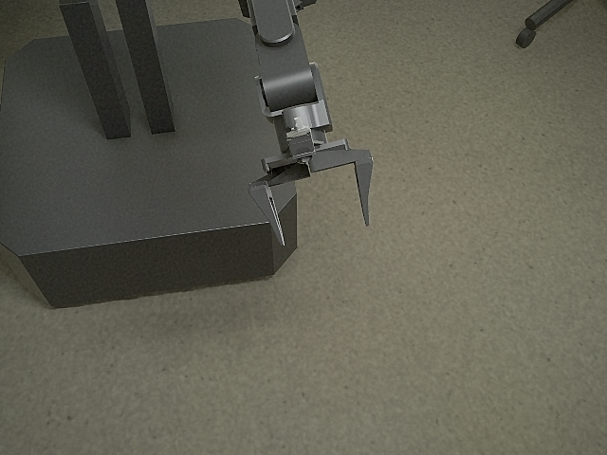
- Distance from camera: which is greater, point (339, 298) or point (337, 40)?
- point (337, 40)
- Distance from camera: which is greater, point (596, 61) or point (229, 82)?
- point (596, 61)
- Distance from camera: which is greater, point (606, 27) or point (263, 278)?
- point (606, 27)
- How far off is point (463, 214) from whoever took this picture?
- about 1.66 m
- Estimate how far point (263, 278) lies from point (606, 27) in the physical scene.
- about 1.28 m
